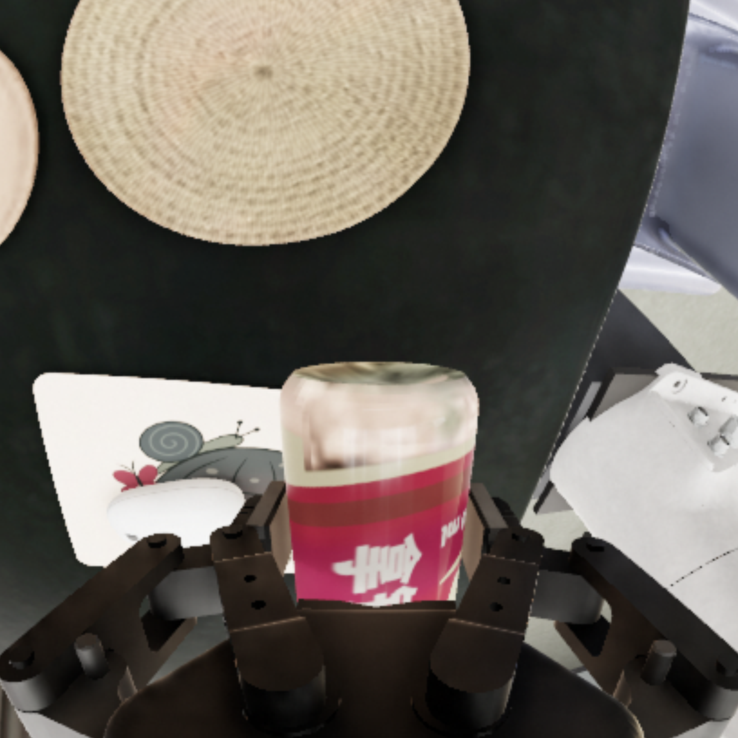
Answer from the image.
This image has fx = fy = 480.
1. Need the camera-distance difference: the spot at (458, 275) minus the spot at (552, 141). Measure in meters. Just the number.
0.041
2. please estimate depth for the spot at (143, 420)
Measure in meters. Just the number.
0.260
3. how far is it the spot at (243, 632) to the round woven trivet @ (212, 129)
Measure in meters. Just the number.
0.179
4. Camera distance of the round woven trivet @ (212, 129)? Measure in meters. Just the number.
0.170
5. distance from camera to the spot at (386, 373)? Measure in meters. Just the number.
0.153
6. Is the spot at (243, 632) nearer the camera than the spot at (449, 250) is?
yes
